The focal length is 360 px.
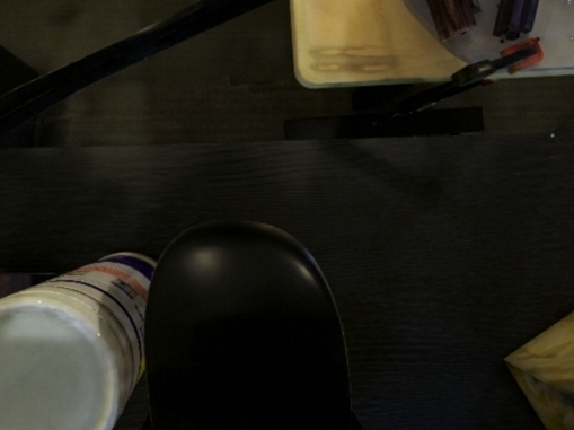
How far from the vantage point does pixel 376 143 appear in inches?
17.32

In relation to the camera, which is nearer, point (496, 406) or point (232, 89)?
point (496, 406)

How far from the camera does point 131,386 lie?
0.23m

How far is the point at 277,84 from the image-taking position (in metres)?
1.15

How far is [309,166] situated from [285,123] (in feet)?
2.17

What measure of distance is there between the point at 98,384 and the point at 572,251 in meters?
0.53

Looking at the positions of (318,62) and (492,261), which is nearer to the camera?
(318,62)

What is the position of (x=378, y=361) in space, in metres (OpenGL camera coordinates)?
(0.101, -0.167, -0.446)

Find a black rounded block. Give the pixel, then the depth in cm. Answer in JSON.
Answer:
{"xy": [219, 379], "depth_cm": 12.1}

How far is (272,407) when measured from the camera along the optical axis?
0.12m

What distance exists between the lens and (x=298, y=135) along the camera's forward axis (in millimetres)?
1059

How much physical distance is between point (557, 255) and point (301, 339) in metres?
0.47

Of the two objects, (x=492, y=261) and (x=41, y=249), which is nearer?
(x=41, y=249)

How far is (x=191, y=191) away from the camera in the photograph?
40.6 cm

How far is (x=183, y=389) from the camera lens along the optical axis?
0.12 m

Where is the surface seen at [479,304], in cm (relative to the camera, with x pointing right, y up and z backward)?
(22.0, -10.2, -46.5)

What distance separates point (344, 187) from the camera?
435mm

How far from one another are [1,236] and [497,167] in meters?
0.59
